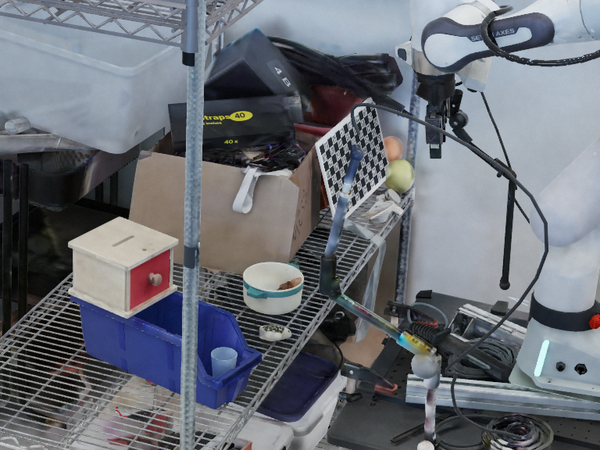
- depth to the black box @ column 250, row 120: 3.70 m
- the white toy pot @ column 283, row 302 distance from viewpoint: 3.45 m
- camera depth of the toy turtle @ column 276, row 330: 3.36 m
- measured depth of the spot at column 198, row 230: 2.72 m
